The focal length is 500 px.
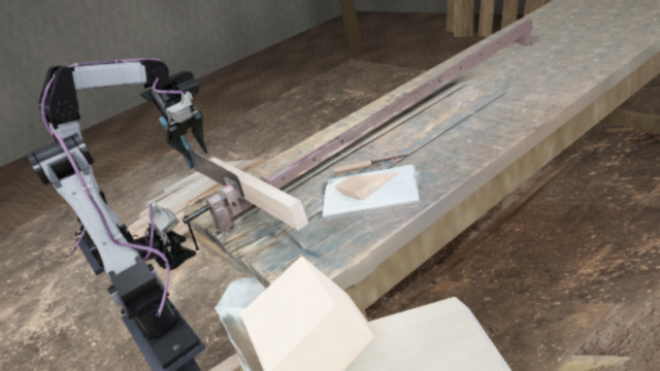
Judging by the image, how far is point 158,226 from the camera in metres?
1.134

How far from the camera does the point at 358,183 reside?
1235 mm

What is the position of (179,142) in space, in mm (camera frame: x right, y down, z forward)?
(-401, -114, 1331)

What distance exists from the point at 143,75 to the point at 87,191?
49.1 cm

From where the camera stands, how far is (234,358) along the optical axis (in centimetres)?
194.1

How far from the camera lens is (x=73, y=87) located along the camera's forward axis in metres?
1.159

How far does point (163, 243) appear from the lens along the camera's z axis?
1.167 m

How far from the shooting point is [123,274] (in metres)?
0.911

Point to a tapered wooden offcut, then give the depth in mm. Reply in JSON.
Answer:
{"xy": [357, 190], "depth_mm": 1204}

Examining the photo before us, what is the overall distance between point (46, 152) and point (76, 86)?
368mm

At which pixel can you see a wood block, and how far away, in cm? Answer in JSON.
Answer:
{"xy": [304, 329], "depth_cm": 42.9}

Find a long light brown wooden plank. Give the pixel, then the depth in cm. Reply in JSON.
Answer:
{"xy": [274, 200], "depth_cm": 109.0}

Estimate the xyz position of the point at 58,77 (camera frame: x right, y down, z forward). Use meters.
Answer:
(-0.618, -0.245, 1.132)

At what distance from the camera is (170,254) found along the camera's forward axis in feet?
3.921

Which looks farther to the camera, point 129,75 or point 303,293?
point 129,75

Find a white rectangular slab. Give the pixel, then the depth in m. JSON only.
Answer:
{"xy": [389, 195], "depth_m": 1.207}

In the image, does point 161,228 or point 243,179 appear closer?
point 161,228

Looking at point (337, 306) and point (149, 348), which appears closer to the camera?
point (337, 306)

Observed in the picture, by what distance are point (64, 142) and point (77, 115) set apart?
0.347 meters

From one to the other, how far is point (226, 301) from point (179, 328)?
0.258 m

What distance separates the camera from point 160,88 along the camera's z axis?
133.6 centimetres
